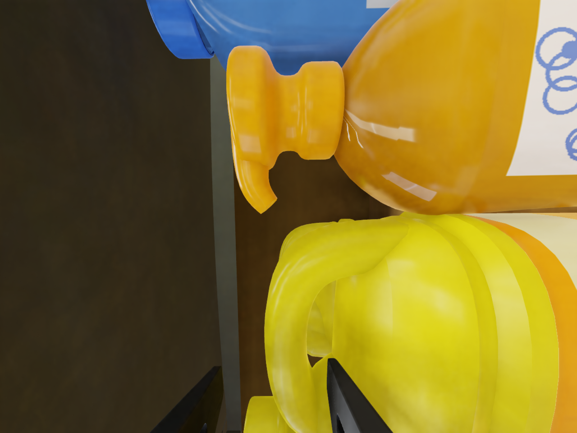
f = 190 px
### Quick one: depth of point x=216, y=312? Use inches.
The camera sees point x=216, y=312 at a depth of 12.8 inches.

### What's the straight distance from point x=529, y=210 over to point x=142, y=347? Use inches.
As the crow flies, point x=529, y=210 to point x=142, y=347 is 13.3 inches.

### which one is more distant point x=28, y=424 or point x=529, y=210
Between point x=529, y=210 and point x=28, y=424, the one that lies farther from the camera is point x=529, y=210.

### distance from camera to point x=342, y=62? Use inches.
Point x=342, y=62 has a depth from the camera of 4.7 inches.

